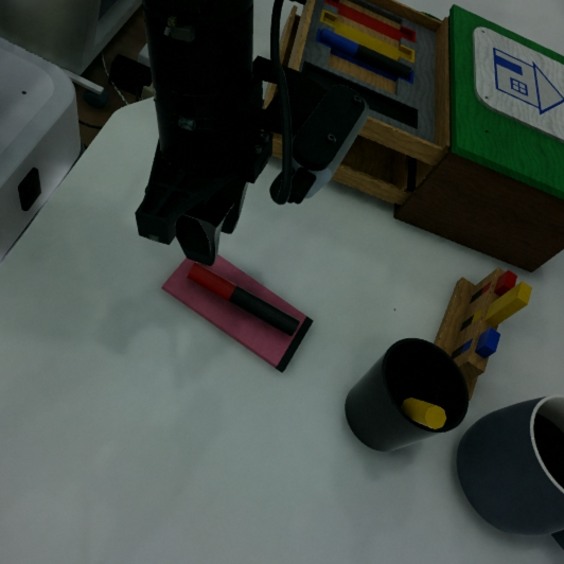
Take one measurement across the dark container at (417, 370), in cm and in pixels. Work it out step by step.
Real size ≈ 9.2 cm
Opposite edges: (365, 445), (452, 358)
Size in pixels = sqrt((452 - 365)^2 + (445 - 358)^2) = 123 px
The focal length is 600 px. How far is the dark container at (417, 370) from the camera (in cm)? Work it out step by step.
Distance from the camera = focal length * real size / size in pixels = 600 * 9.2 / 123 = 44.9 cm
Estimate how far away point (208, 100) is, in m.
0.320
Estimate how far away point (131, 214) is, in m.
0.502
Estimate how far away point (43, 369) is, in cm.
41.0
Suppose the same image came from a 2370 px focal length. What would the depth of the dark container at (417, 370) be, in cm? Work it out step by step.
Distance from the camera = focal length * real size / size in pixels = 2370 * 9.2 / 123 = 177.3 cm
